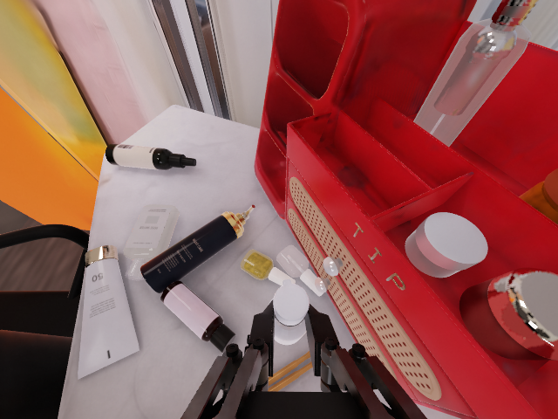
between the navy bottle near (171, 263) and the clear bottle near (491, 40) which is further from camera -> The navy bottle, it's more distant.
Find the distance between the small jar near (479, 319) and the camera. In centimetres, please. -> 11.9 cm from the camera.
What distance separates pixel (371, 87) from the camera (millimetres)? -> Approximately 194 mm.
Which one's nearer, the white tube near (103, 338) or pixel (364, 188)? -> Pixel (364, 188) is the nearer one.
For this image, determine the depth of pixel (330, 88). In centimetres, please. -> 18.8 cm, roughly.
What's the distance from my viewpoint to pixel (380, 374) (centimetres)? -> Pixel (380, 374) sits about 8.7 cm away.
